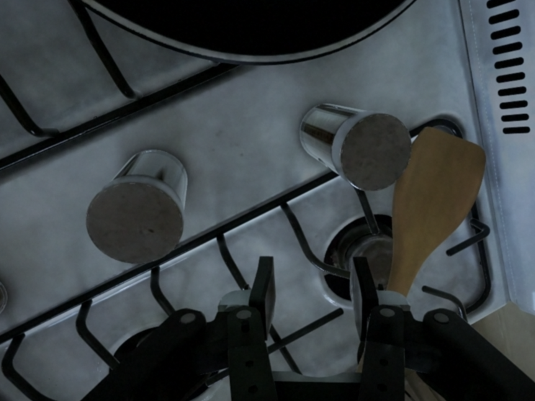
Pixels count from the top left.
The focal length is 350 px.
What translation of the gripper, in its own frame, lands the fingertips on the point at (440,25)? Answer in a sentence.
The hand-frame displacement from the fingertips to the point at (440,25) is 10.3 cm to the right, 12.2 cm up and 16.1 cm forward.
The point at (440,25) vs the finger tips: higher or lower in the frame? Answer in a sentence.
In the frame, the point at (440,25) appears higher than the finger tips.
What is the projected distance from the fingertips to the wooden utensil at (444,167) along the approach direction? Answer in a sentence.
The along-axis distance from the fingertips to the wooden utensil at (444,167) works out to 11.9 cm.
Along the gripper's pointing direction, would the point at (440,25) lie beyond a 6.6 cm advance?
Yep
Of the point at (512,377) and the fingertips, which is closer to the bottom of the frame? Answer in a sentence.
The point at (512,377) is nearer the bottom of the frame than the fingertips.
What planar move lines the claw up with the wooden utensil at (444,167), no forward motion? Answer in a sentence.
In its own frame, the gripper should go toward the wooden utensil at (444,167) by 10.7 cm to the right and 1.9 cm up.
